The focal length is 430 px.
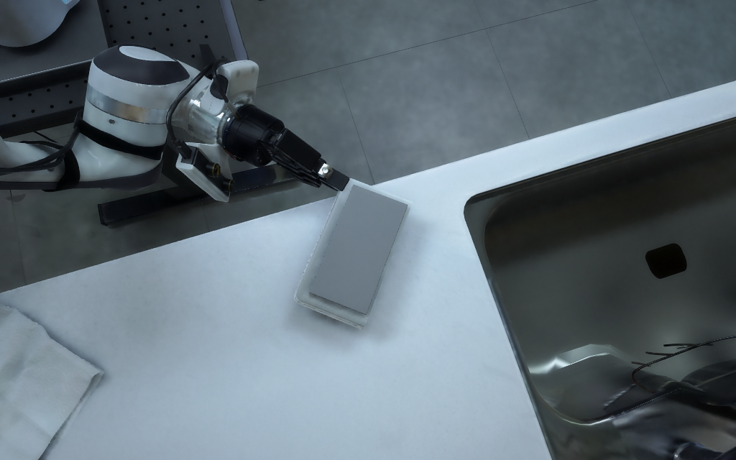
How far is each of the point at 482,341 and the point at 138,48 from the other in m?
0.585

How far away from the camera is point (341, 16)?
5.369 feet

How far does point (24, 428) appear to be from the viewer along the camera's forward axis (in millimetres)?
537

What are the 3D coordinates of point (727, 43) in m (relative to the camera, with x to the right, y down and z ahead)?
(1.419, -0.737, 1.706)

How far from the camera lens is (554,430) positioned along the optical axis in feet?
1.944

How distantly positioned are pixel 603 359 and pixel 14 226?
1738 mm

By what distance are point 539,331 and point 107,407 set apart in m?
0.706

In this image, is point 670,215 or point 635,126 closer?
point 635,126

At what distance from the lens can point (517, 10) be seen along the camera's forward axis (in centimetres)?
168.3

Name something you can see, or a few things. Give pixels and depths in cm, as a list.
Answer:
- grey rectangular slab [348, 246]: 55.1 cm

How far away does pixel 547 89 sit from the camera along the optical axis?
162.5 cm

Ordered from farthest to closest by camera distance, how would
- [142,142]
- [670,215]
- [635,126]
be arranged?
1. [670,215]
2. [635,126]
3. [142,142]

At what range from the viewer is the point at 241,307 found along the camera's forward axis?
586 millimetres

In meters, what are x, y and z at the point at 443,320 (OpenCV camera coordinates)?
(0.104, 0.126, 0.597)

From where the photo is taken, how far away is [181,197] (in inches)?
55.92

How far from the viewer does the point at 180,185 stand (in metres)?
1.310

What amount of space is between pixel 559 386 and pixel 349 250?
47.7 cm

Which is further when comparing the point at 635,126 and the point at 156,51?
the point at 635,126
